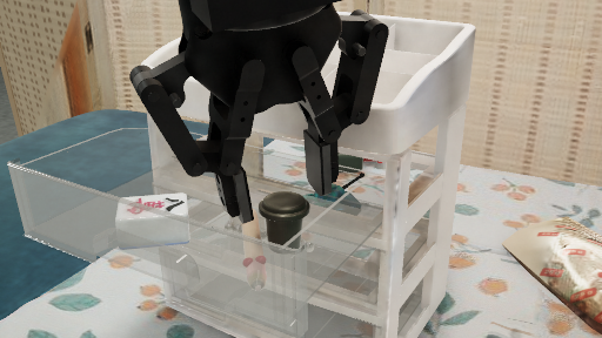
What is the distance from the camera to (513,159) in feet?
3.474

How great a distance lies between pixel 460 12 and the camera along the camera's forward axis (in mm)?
1021

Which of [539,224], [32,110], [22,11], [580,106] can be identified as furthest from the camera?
[32,110]

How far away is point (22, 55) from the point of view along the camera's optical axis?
1.364m

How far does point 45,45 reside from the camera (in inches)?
49.64

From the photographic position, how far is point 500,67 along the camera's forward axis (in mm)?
1018

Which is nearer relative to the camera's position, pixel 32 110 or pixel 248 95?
pixel 248 95

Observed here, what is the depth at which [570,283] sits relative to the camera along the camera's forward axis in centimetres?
56.0

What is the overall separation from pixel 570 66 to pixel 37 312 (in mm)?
830

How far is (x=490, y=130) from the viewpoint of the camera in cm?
106.2

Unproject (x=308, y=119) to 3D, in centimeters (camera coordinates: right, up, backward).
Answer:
(0.4, 2.9, -35.7)

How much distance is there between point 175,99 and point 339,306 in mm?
220

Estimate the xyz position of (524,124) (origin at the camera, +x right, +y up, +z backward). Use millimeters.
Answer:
(375, 74, -1029)

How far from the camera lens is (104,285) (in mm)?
583

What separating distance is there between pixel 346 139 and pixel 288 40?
0.327 ft

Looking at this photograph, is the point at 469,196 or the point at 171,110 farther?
the point at 469,196

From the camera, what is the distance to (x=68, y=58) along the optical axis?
3.939ft

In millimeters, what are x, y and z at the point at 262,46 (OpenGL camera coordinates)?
(-19, 60, -300)

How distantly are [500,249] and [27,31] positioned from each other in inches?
43.04

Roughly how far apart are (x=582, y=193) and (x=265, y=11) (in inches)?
26.56

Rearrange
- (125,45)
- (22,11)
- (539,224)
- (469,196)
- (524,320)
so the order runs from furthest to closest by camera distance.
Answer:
(22,11) > (125,45) > (469,196) > (539,224) > (524,320)

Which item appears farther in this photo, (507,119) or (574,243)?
(507,119)

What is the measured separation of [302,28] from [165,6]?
85.1 cm
